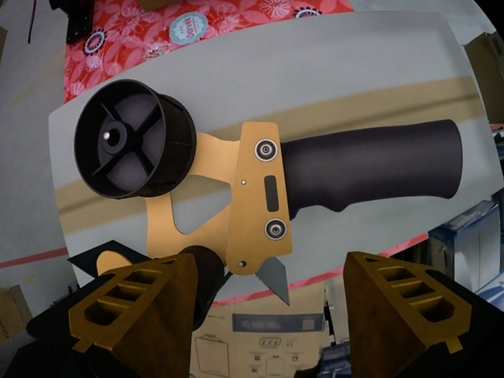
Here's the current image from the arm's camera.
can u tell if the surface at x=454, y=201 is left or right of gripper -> Right.
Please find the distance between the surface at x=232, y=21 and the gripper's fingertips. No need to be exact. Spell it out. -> Sixteen inches.
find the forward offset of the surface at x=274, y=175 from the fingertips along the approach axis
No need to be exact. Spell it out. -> One inch.
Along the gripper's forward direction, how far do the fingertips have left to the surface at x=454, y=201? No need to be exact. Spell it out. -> Three inches.
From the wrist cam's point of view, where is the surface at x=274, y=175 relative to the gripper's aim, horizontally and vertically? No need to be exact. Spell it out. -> Zero inches right, one inch up.
